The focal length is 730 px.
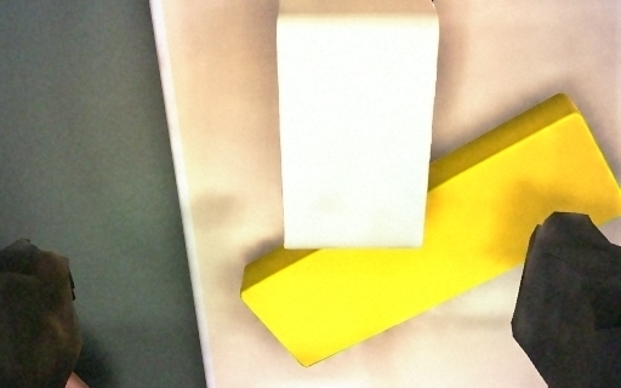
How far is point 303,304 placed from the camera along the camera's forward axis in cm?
15.0

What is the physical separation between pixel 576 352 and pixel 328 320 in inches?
3.33

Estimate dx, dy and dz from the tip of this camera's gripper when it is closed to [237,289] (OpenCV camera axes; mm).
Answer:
(-15, 12, 71)

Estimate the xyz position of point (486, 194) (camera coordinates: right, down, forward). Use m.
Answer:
(0.033, 0.000, 0.136)

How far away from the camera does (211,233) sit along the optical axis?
0.503ft

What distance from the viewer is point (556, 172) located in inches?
5.27

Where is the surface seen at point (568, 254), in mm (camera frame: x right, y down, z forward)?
(26, 6, 75)

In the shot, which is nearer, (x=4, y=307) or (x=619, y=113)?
(x=4, y=307)

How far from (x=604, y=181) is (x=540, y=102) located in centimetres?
1.9

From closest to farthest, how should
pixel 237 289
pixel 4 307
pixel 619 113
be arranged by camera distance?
pixel 4 307 → pixel 619 113 → pixel 237 289

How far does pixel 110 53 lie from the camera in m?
0.139

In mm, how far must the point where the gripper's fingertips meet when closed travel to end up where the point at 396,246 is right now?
25

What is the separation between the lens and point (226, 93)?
0.450 feet

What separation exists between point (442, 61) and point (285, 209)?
0.152ft

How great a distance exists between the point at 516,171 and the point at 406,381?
6.5cm

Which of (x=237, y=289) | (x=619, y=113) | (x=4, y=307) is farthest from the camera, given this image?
(x=237, y=289)

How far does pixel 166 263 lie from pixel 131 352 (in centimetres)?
2.9

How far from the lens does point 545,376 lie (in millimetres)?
82

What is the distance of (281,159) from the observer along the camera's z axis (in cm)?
10.3

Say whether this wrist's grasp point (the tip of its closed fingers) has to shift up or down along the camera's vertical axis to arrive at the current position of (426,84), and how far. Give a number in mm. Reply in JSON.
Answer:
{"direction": "up", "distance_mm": 24}

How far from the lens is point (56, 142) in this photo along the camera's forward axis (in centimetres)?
14.9

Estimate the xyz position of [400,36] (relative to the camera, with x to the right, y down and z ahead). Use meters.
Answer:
(0.012, -0.020, 0.094)

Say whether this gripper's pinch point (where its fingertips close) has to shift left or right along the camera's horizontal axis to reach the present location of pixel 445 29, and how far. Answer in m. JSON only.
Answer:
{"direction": "right", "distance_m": 0.026}

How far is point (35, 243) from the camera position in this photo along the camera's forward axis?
0.162 m

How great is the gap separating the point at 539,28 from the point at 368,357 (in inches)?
3.29

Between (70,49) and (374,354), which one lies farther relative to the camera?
(374,354)
